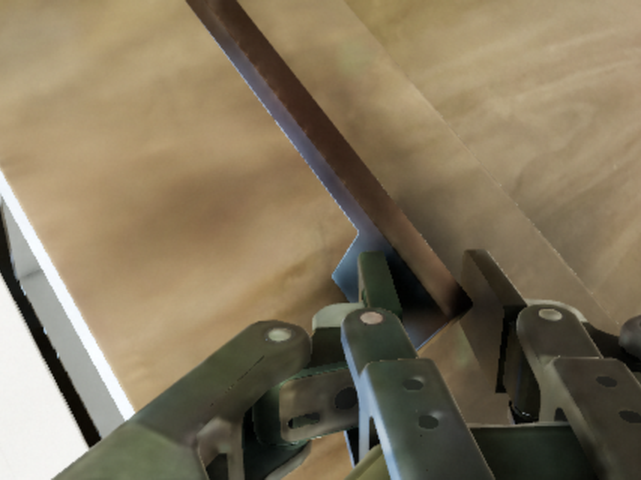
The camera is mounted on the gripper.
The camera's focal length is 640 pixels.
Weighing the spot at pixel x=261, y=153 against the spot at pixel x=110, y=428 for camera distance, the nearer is the spot at pixel x=261, y=153.
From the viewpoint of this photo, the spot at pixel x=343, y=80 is 239mm away.
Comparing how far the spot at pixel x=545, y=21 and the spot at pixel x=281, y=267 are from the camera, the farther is the spot at pixel x=545, y=21.
